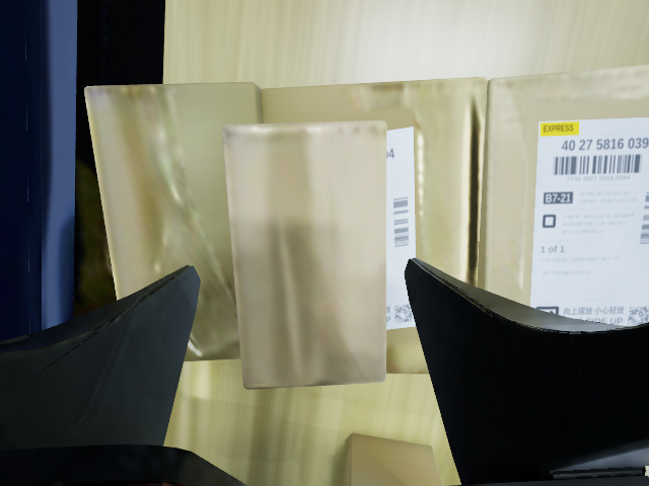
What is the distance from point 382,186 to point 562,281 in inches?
5.66

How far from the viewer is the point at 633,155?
21.3cm

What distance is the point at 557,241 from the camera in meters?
0.226

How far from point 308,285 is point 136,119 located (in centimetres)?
14.4

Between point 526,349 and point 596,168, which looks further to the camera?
point 596,168

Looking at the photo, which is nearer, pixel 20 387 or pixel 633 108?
pixel 20 387

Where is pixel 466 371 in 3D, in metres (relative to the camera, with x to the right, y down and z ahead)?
(0.039, 0.035, 0.101)

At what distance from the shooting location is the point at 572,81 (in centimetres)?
20.8

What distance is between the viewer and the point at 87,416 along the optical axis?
0.080m

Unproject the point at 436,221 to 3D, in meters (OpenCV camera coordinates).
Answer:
(0.071, -0.014, 0.231)

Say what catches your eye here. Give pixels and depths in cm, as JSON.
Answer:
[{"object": "small brown parcel", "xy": [331, 234], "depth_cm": 17.8}]

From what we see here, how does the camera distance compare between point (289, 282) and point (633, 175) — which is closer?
point (289, 282)

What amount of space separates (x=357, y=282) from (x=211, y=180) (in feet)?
0.368

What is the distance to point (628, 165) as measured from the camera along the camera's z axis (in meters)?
0.214

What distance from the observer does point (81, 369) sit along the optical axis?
0.255ft

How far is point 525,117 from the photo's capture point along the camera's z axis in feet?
0.700

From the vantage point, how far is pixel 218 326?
24.5cm

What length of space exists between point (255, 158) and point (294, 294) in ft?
0.224
